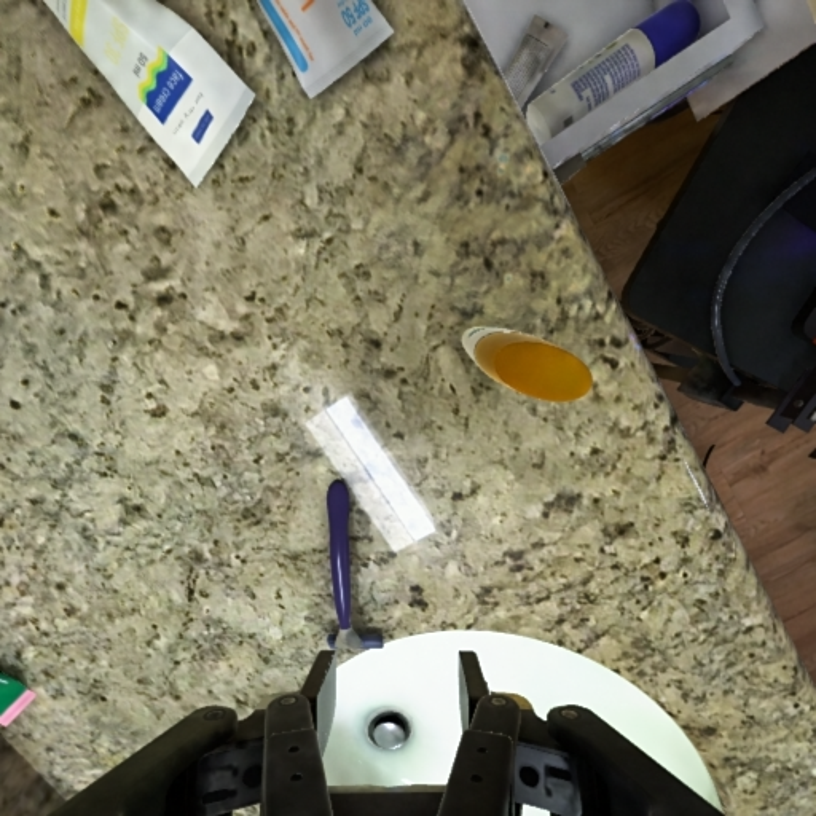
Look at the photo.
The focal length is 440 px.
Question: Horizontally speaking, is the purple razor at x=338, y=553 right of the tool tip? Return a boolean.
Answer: false

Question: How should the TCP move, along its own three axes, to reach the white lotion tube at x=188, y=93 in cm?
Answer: Go 10.9 centimetres to the left, 27.1 centimetres up and 1.9 centimetres forward.

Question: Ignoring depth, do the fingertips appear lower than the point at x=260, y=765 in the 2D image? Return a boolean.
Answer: False.

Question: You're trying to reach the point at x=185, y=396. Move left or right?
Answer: Confirmed: left.

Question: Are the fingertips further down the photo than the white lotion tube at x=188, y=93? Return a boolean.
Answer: True.

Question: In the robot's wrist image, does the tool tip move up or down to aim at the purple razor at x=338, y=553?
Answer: Up in the wrist-cam view.

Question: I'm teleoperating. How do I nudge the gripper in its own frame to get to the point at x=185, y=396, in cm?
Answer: The TCP reaches the point at x=185, y=396 after a tool-frame translation of 13.7 centimetres to the left, 12.5 centimetres up and 9.1 centimetres forward.

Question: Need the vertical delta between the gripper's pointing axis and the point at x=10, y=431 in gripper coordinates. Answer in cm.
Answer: You need 10.4 centimetres up.

